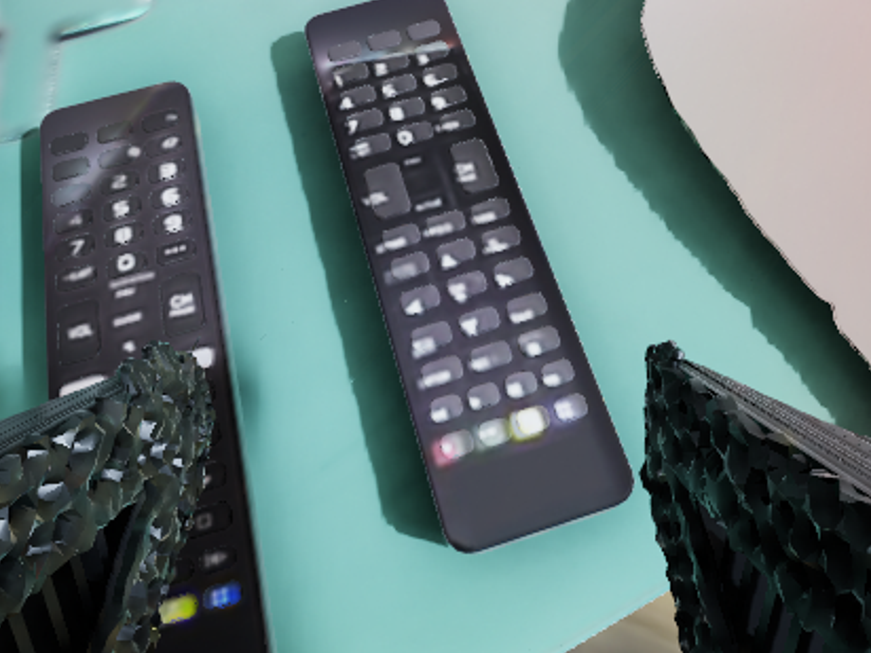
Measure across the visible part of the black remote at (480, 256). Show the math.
Real span ≈ 4.5 cm
Opposite edges: (376, 291), (538, 237)
Span in pixels = sqrt((538 - 376)^2 + (291 - 237)^2) = 171 px
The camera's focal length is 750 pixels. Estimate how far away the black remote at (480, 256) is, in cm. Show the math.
Distance from the camera = focal length * real span / span in pixels = 750 * 4.5 / 171 = 19.7 cm
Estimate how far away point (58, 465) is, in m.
0.07
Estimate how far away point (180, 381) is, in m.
0.10
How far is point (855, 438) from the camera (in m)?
0.07
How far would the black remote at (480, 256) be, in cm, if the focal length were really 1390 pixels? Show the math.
Distance from the camera = focal length * real span / span in pixels = 1390 * 4.5 / 171 = 36.6 cm
